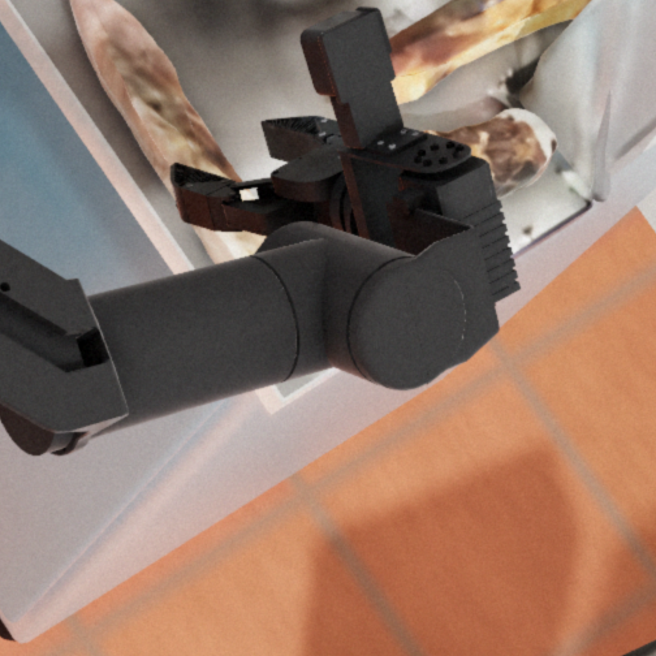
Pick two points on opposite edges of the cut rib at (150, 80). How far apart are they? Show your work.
Physical size ≈ 4.8 cm
Edges: (114, 104), (174, 66)
Size in the image = √((174 - 114)² + (104 - 66)²) = 71 px
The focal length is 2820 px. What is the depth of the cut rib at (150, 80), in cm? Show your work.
Distance = focal length × physical size / size in the image = 2820 × 4.8 / 71 = 190.6 cm
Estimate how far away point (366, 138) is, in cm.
166.5
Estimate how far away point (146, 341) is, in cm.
150.7
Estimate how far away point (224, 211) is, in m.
1.760
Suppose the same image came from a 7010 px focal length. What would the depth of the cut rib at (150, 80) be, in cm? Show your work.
Distance = focal length × physical size / size in the image = 7010 × 4.8 / 71 = 473.9 cm
